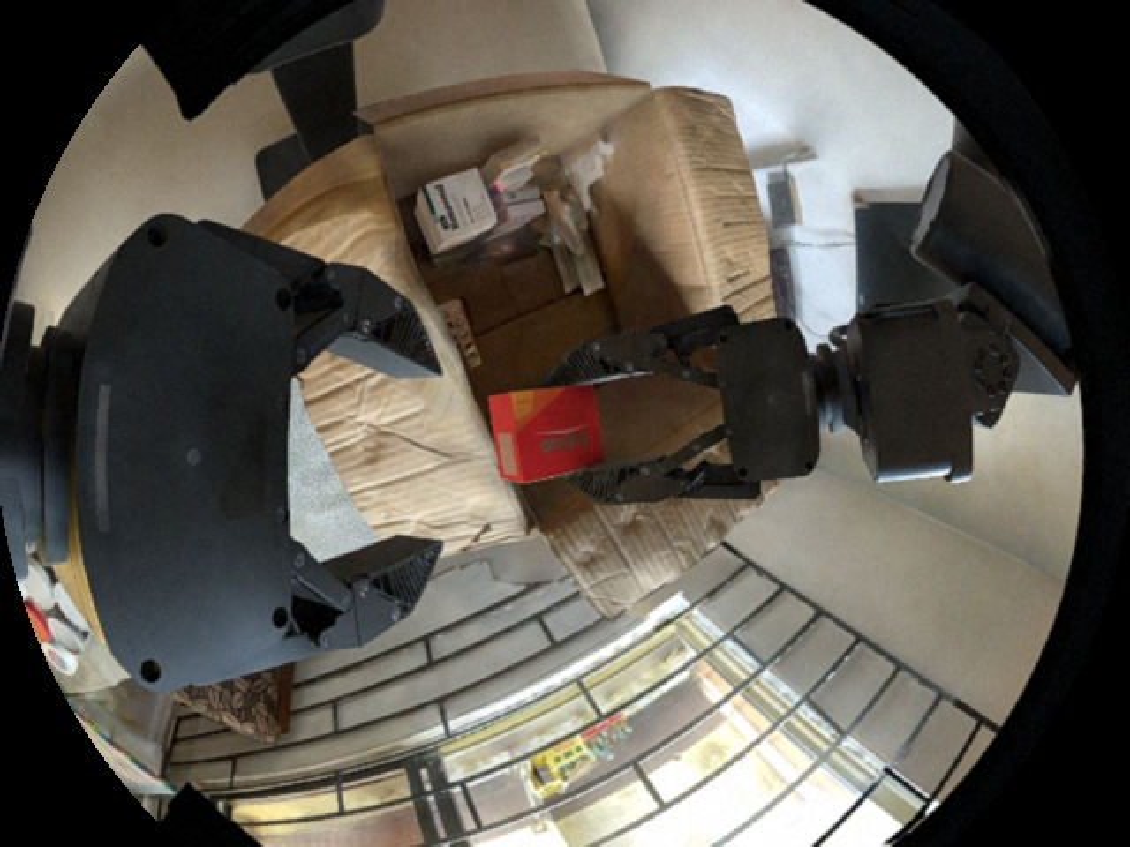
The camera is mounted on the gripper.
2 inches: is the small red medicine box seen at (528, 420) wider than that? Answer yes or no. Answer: Yes.
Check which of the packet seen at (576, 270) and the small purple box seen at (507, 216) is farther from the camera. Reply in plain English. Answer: The packet sits farther back.
